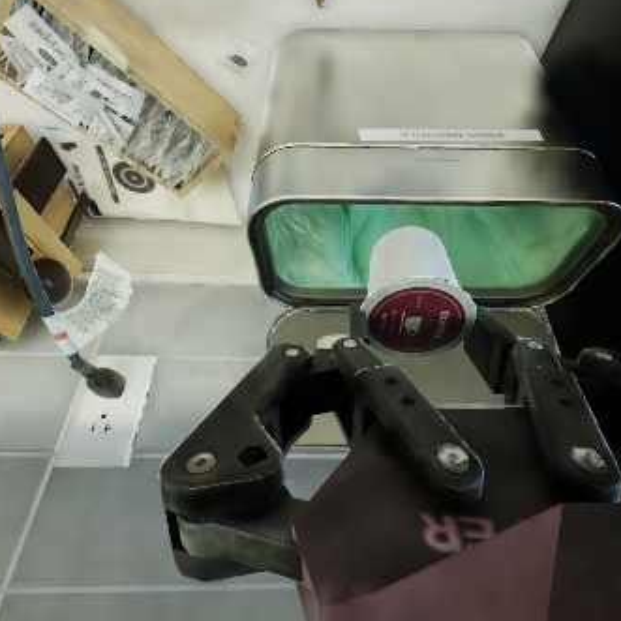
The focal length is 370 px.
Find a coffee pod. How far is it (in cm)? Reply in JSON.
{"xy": [404, 301], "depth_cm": 15.1}
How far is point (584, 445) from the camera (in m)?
0.07
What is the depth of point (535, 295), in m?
0.31
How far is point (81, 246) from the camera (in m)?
0.48
